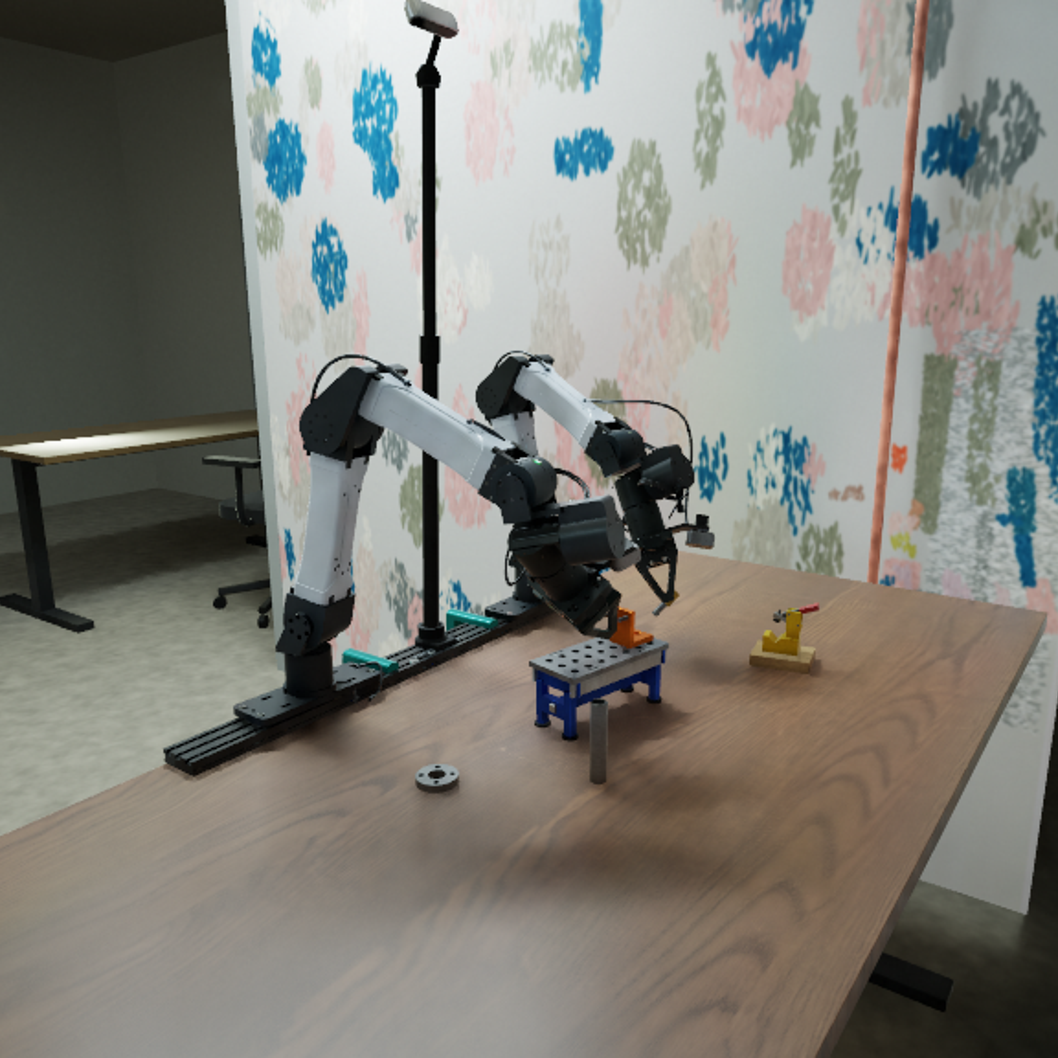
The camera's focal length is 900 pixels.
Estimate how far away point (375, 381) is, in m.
1.053
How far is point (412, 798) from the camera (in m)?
1.018
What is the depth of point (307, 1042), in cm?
67.9
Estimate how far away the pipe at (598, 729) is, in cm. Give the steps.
Actual size ≈ 10.1 cm
Opposite edges: (598, 697), (598, 784)
Size in pixels = 784 - 697 = 87 px
Depth = focal length · actual size / size in pixels = 900 · 10.1 / 87 = 104.5 cm
